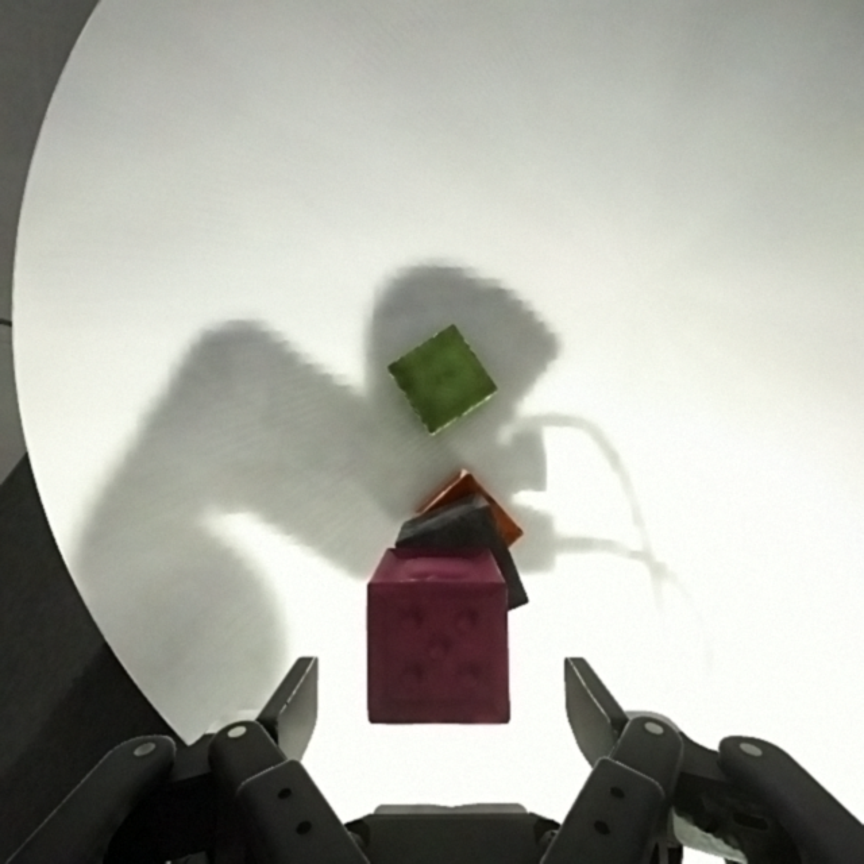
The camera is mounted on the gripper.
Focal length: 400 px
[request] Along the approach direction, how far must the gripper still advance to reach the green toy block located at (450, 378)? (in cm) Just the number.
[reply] 10.8
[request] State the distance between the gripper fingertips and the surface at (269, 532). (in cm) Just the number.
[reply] 20.9
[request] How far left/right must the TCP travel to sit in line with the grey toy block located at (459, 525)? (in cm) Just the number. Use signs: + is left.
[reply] -1.1
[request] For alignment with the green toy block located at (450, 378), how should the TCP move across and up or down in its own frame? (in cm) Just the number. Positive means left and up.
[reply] (-0.9, 13.2)
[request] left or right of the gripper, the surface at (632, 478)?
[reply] right
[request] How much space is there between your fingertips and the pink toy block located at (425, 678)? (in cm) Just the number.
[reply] 1.0
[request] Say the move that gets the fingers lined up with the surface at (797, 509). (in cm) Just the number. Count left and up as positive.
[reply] (-28.1, 3.9)
